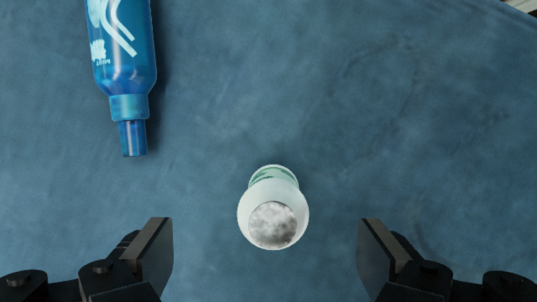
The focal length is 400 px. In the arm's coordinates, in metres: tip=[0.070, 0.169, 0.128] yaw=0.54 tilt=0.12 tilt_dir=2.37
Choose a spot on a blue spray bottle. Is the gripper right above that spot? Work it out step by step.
Blue spray bottle: at (131, 44)
Spot straight below the gripper: (266, 220)
Error right in the image ~ -0.089 m
Error up in the image ~ 0.092 m
Image right, in the arm's axes = (cos(yaw), sin(yaw)) = (cos(0.54), sin(0.54)) = (0.858, 0.514)
Image up, in the arm's axes = (-sin(yaw), cos(yaw)) = (-0.514, 0.858)
Move = error right * image right + error up * image up = -0.089 * (0.858, 0.514) + 0.092 * (-0.514, 0.858) = (-0.124, 0.033) m
Goal = tip + move = (0.070, 0.169) + (-0.124, 0.033) = (-0.054, 0.202) m
Length of the move = sqrt((-0.124)**2 + 0.033**2) = 0.128 m
Lined up (within 0.02 m)? 0.128 >= 0.02, so no
